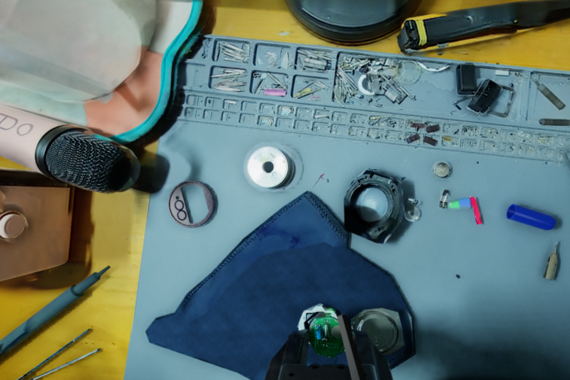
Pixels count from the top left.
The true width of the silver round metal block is 35mm.
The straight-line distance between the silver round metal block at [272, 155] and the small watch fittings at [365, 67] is 90mm.
